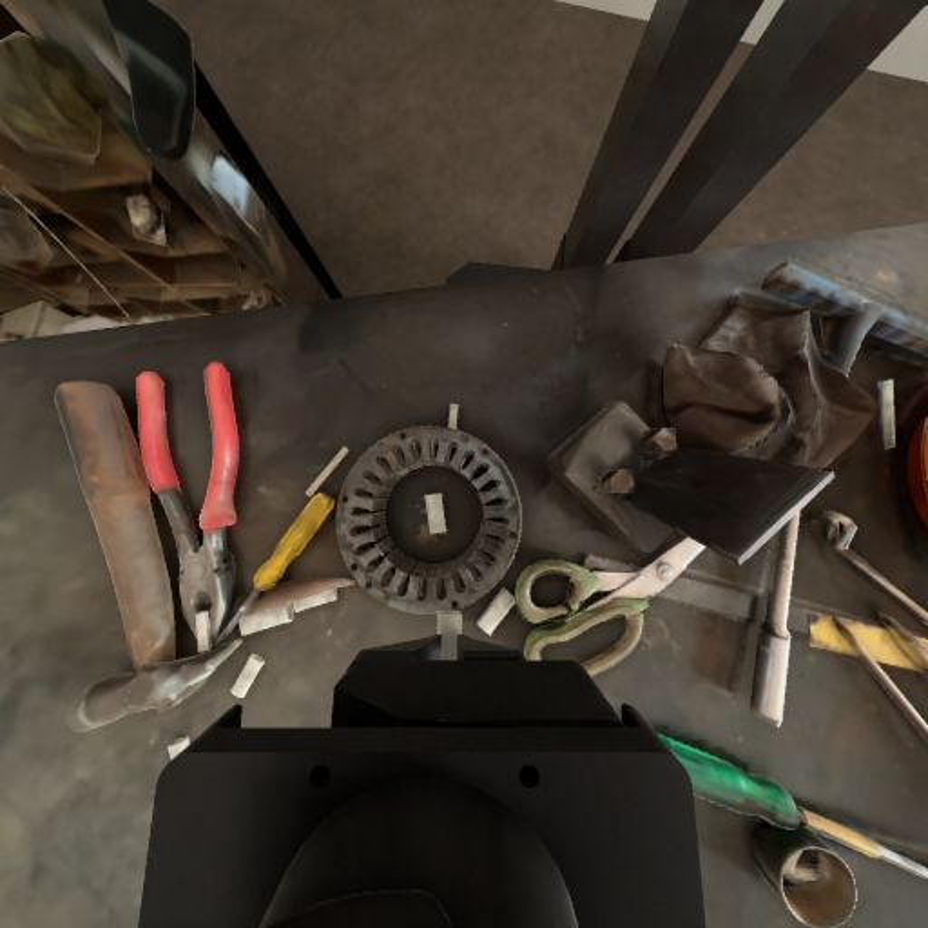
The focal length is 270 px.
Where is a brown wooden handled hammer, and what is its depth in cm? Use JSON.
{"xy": [153, 651], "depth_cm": 18.7}
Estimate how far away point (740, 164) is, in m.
0.246
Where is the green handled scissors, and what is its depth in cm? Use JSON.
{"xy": [629, 586], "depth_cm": 20.2}
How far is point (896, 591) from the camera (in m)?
0.203
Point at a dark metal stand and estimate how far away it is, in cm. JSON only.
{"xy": [595, 457], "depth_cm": 19.9}
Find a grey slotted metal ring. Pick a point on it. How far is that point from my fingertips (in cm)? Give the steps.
Where the fingertips would meet: pixel (450, 648), depth ~ 14.8 cm
Grey slotted metal ring: pixel (423, 595), depth ~ 19.2 cm
Forward = object depth - fingertip depth = 19.2 - 14.8 = 4.4 cm
Right of the fingertips ~ -2.1 cm
Down from the fingertips ~ -0.8 cm
Total distance = sqrt(forward**2 + right**2 + down**2) = sqrt(4.4**2 + (-2.1)**2 + (-0.8)**2) = 4.9 cm
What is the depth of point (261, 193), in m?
0.539
